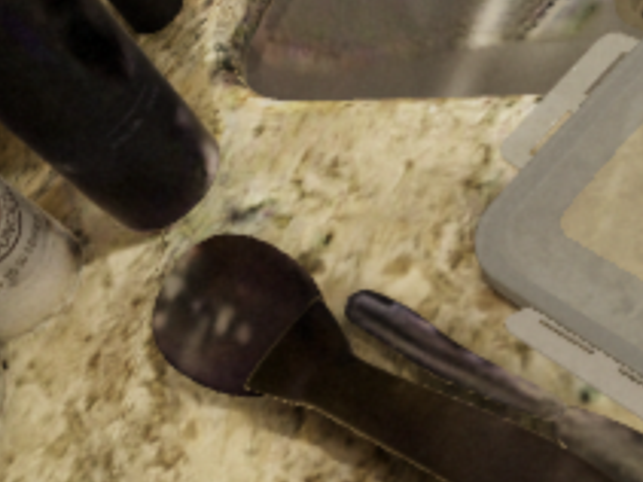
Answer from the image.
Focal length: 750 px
Looking at the surface at (x=105, y=154) and the surface at (x=574, y=474), the camera sits closer to the surface at (x=574, y=474).
When the surface at (x=187, y=169) and the surface at (x=522, y=392) are compared by camera distance, the farther is the surface at (x=187, y=169).
Going straight from the surface at (x=10, y=59) to the surface at (x=574, y=474) covers 27.8 centimeters.
As the crow flies, the surface at (x=187, y=169) to the surface at (x=114, y=62) is 6.1 centimeters.
Measured from the camera, the surface at (x=114, y=62) is 37.0 centimeters away.
The distance from the camera to the surface at (x=138, y=382) is 36.6 centimeters.
From the lens, the surface at (x=10, y=59) is about 34.5 centimeters away.
